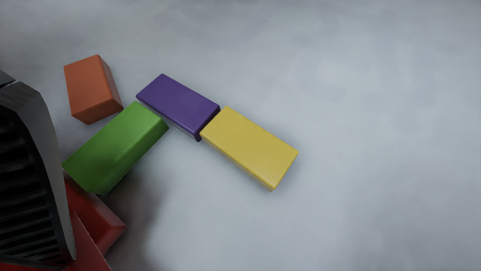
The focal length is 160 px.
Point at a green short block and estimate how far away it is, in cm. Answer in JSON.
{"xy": [126, 145], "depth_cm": 10.7}
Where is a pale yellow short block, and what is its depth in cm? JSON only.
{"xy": [227, 135], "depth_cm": 10.9}
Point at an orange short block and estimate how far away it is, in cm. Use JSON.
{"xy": [88, 88], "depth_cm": 13.0}
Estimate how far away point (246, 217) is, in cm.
10.1
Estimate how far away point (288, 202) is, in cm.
10.4
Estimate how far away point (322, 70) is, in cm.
15.4
